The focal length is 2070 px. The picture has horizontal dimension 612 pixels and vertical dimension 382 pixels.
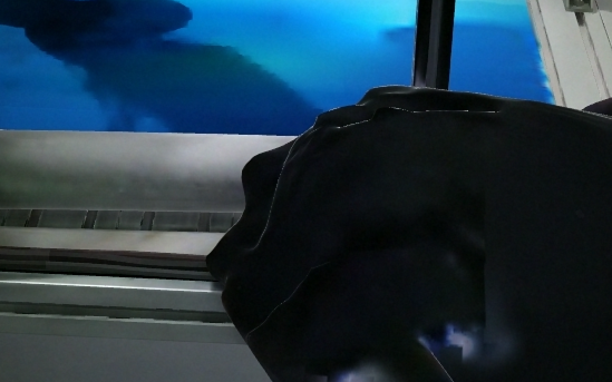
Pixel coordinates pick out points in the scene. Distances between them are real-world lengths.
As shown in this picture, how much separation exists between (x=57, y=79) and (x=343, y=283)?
50.9cm

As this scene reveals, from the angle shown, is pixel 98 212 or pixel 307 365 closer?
pixel 307 365

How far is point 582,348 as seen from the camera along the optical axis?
149.4 cm

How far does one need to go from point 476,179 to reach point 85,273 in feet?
1.005

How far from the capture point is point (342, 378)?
1.463 metres

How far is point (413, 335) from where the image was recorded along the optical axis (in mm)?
1471

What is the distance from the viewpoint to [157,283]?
154.8cm

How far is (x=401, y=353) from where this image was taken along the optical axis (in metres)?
1.465

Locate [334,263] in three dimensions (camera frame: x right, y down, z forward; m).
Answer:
(0.021, 0.053, 1.501)

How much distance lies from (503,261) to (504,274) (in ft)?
0.033

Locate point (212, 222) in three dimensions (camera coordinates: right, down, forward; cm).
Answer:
(-7.5, 2.5, 164.9)

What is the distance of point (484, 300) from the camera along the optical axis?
4.898 ft

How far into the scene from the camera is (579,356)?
4.908 feet

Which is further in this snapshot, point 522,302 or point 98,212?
point 98,212

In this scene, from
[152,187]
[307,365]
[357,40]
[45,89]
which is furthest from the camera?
[357,40]

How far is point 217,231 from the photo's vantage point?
5.362 ft

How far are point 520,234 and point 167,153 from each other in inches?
11.95

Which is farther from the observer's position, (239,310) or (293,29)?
(293,29)

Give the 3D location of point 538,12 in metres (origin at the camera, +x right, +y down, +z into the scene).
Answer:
(0.245, -0.188, 2.175)

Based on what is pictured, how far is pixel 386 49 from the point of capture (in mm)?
2007

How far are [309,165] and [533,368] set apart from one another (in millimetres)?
223

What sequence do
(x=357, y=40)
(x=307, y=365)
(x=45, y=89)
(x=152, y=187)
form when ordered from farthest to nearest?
(x=357, y=40)
(x=45, y=89)
(x=152, y=187)
(x=307, y=365)

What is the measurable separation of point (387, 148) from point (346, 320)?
139 millimetres
